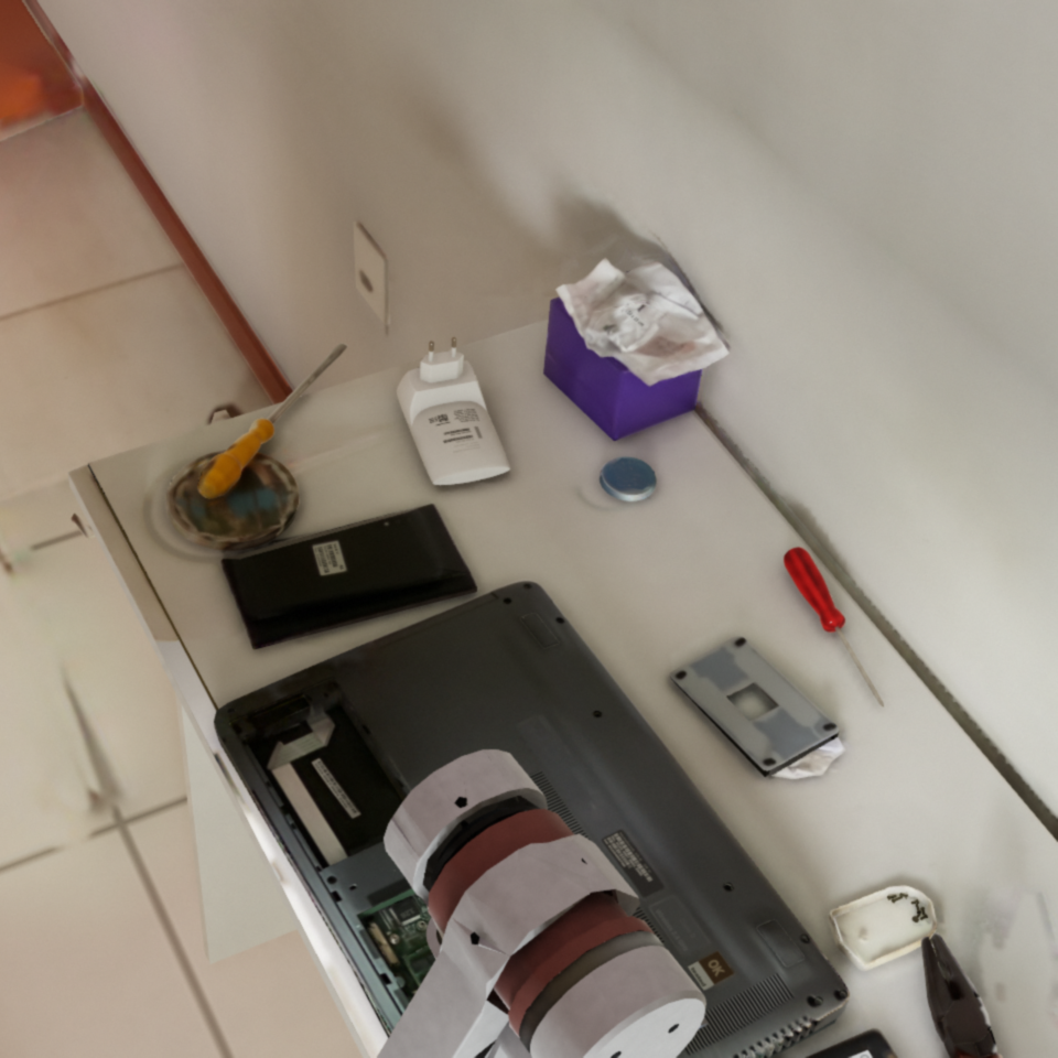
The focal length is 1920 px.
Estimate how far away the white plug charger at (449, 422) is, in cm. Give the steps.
Physical size ≈ 10.5 cm
Opposite edges: (425, 356), (472, 481)
Apparent size = √((472 - 425)² + (481 - 356)²) = 134 px
Distance from the camera = focal length · physical size / apparent size = 1920 · 10.5 / 134 = 150.4 cm
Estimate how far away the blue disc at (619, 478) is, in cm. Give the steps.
Physical size ≈ 4.4 cm
Opposite edges: (599, 478), (656, 478)
Apparent size = 656 - 599 = 57 px
Distance from the camera = focal length · physical size / apparent size = 1920 · 4.4 / 57 = 148.2 cm
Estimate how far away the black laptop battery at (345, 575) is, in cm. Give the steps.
Physical size ≈ 17.1 cm
Opposite edges: (235, 604), (457, 546)
Apparent size = √((457 - 235)² + (604 - 546)²) = 229 px
Distance from the camera = focal length · physical size / apparent size = 1920 · 17.1 / 229 = 143.4 cm
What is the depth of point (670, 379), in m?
1.493
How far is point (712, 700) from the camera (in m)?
1.331
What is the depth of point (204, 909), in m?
1.965
